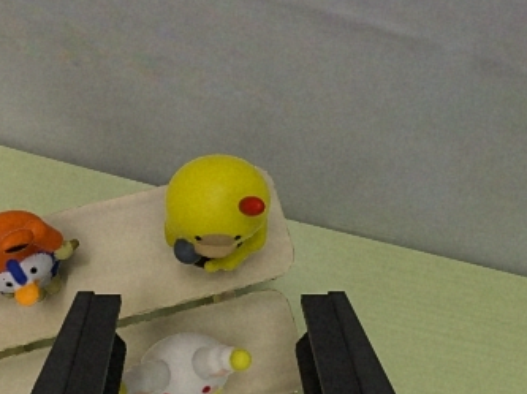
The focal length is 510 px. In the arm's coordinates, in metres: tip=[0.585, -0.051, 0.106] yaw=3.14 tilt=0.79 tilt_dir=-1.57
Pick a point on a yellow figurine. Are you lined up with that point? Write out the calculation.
Yellow figurine: pixel (230, 227)
Spot straight below the gripper: (208, 326)
Offset right in the image: about 0.007 m
Offset up in the image: about 0.031 m
Image right, in the arm's axes = (cos(yaw), sin(yaw)) = (cos(3.14), sin(3.14)) = (-1.000, 0.002)
Image up, in the arm's axes = (-sin(yaw), cos(yaw)) = (-0.002, -1.000)
Move = offset right * image right + offset up * image up = 0.007 * (-1.000, 0.002) + 0.031 * (-0.002, -1.000) = (-0.007, -0.031) m
Goal = tip + move = (0.585, -0.051) + (-0.007, -0.031) = (0.578, -0.082) m
Distance to move = sqrt((-0.007)^2 + (-0.031)^2) = 0.032 m
Lined up (within 0.02 m)? 0.032 >= 0.02, so no
